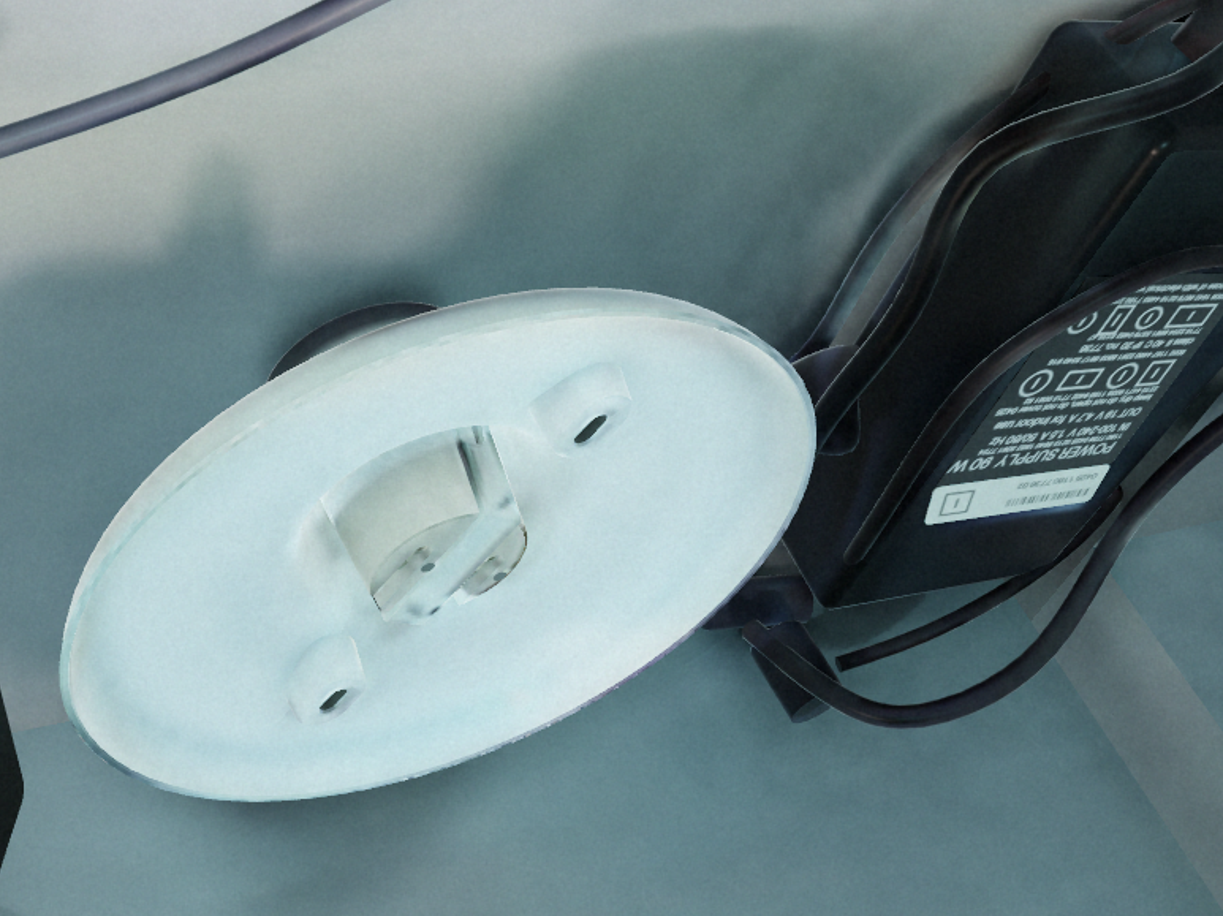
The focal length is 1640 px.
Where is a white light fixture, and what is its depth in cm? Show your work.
Pixel: (641, 461)
Opposite edges: (65, 710), (779, 353)
Size in pixels = sqrt((779 - 65)**2 + (710 - 353)**2) = 798 px
Actual size ~ 14.2 cm
Distance = focal length * actual size / size in pixels = 1640 * 14.2 / 798 = 29.2 cm
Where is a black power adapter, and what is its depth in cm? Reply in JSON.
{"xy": [964, 401], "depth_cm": 34.1}
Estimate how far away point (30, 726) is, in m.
0.382
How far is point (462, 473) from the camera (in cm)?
29.6
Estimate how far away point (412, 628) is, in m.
0.332
